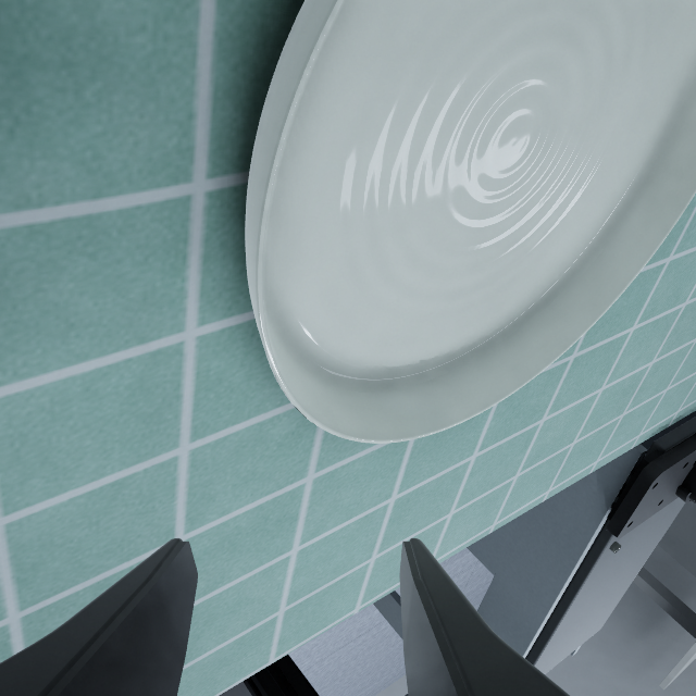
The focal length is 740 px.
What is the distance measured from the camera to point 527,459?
14.49 inches

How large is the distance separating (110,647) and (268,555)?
18.1 cm

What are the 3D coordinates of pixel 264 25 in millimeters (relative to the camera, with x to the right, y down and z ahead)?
(-15, -60, 137)

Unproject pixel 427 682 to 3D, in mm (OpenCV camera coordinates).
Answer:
(10, 40, 89)

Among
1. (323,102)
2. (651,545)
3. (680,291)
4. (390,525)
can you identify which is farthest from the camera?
(651,545)

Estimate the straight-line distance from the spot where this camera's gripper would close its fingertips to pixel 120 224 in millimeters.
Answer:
71

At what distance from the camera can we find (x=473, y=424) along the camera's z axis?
0.302m

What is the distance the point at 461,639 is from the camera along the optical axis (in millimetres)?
79

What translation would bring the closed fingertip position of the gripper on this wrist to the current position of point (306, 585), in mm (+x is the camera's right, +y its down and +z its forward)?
(-8, 60, 171)

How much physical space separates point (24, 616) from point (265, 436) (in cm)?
7.8

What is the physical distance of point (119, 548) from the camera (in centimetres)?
20.3

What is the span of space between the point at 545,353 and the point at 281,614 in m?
0.145

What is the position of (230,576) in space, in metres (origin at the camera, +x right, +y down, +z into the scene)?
(-0.040, 0.077, 0.250)

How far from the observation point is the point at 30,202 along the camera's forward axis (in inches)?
5.08

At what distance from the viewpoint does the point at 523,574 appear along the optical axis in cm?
62.4

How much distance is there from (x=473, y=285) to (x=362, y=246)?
0.057m

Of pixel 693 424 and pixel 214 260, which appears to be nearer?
pixel 214 260

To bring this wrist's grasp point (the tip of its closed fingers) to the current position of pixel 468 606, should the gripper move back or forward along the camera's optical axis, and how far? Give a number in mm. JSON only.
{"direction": "back", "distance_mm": 33}

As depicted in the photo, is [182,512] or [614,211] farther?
[614,211]

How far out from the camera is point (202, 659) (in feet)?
0.900

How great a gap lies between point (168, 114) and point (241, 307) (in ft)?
0.175

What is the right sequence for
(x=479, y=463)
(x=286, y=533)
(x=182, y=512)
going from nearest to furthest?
(x=182, y=512) < (x=286, y=533) < (x=479, y=463)

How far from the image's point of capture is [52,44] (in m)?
0.116

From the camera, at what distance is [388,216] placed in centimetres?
18.6

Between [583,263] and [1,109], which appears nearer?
[1,109]

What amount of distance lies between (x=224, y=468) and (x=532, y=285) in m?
0.122

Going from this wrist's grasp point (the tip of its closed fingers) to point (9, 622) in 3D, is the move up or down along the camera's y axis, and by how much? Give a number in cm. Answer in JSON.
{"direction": "down", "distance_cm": 3.7}
